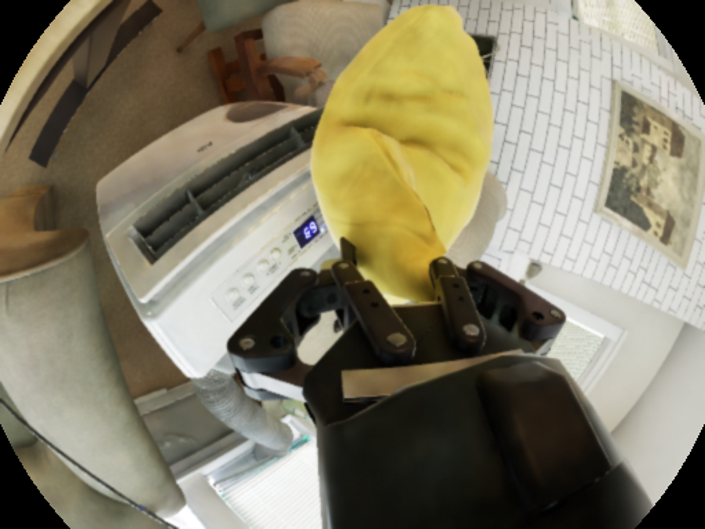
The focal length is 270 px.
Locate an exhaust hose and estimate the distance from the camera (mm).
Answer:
[226, 409], 641 mm

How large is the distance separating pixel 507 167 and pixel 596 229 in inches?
22.45

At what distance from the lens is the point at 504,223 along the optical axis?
1.199 metres

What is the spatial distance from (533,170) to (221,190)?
1.366 metres

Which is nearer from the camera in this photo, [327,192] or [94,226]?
[327,192]

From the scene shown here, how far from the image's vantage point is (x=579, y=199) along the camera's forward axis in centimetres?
95.0

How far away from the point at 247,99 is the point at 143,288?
104.8 cm

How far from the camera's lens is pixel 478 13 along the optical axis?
965 millimetres

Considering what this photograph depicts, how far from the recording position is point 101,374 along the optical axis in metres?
0.260

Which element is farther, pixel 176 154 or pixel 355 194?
pixel 176 154

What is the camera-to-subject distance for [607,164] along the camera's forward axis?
79.0cm

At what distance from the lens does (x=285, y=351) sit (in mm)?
78

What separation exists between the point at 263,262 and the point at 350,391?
10.59 inches

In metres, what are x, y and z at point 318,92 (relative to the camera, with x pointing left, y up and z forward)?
(0.078, 0.397, 0.526)

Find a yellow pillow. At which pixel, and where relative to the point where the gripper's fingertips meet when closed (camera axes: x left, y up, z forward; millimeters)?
(417, 131), offset (-42, 109, 40)

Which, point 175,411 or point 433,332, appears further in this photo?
point 175,411

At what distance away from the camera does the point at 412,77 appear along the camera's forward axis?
164mm

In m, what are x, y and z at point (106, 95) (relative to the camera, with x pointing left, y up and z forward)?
(0.800, 0.549, 0.471)

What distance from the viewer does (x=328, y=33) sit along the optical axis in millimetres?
598
